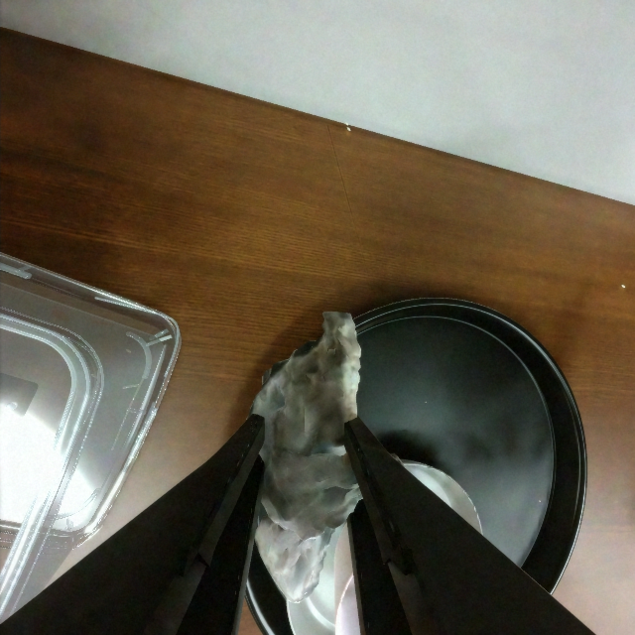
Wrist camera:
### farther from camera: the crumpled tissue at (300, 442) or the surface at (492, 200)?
The surface at (492, 200)

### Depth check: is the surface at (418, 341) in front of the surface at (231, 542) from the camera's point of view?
No

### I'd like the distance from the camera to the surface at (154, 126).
18.2cm

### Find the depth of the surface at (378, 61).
16.0cm

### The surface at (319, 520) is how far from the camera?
6.8cm

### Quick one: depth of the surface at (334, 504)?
6.6cm

